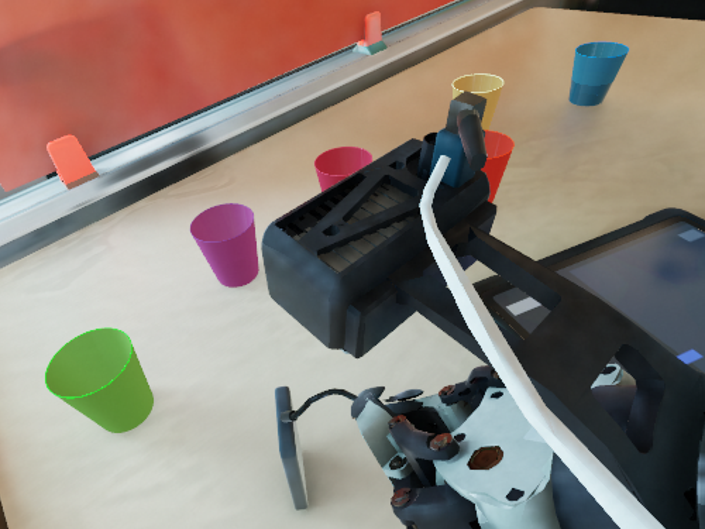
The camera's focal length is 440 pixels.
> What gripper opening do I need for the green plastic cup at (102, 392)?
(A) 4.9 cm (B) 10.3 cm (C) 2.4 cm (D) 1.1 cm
B
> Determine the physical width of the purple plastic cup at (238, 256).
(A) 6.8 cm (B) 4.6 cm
A
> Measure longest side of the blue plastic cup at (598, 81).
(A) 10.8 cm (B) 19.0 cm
A
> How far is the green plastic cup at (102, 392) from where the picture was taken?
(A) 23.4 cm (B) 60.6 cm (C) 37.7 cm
C
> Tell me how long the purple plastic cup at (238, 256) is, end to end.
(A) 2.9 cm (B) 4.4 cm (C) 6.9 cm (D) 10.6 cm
D
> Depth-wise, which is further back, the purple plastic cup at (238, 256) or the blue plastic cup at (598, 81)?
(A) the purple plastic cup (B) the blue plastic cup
B
